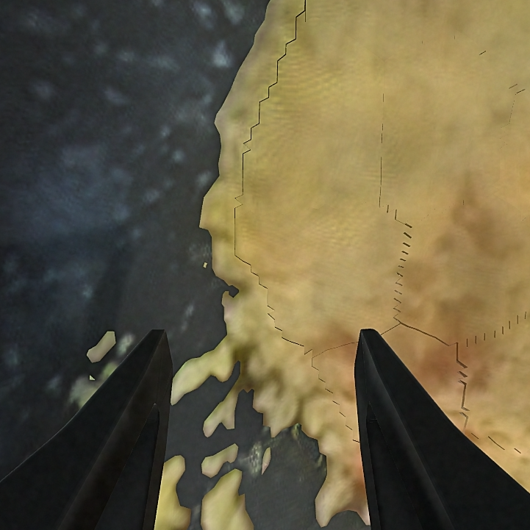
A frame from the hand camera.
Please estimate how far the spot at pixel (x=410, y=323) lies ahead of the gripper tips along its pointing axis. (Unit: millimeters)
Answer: about 90 millimeters
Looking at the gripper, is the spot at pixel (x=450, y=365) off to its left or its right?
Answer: right
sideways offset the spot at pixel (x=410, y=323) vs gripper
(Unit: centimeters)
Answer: right by 6.7 centimeters
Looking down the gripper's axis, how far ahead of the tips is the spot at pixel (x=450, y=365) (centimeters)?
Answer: about 8.1 centimeters
